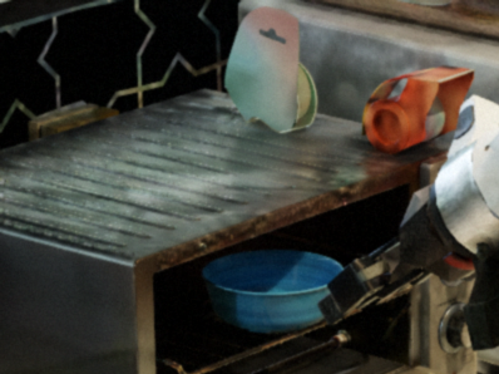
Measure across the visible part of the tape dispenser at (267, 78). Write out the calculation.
True size: about 10.7 cm
Edge pixels: (250, 12), (282, 132)
Size in pixels = sqrt((282 - 250)^2 + (132 - 12)^2) = 124 px
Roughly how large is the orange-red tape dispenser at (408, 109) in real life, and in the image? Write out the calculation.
True size: about 9.6 cm
Edge pixels: (362, 127), (468, 88)
Size in pixels = sqrt((468 - 362)^2 + (127 - 88)^2) = 113 px
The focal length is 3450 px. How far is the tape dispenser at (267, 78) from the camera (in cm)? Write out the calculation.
Depth = focal length * true size / size in pixels = 3450 * 10.7 / 124 = 297.7 cm
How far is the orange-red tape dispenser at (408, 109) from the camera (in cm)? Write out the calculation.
Depth = focal length * true size / size in pixels = 3450 * 9.6 / 113 = 293.1 cm
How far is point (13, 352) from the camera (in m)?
2.76
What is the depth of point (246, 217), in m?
2.75
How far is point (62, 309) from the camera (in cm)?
270.7
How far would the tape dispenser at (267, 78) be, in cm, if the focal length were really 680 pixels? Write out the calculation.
Depth = focal length * true size / size in pixels = 680 * 10.7 / 124 = 58.7 cm
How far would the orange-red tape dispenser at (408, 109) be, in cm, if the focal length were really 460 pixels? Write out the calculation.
Depth = focal length * true size / size in pixels = 460 * 9.6 / 113 = 39.1 cm
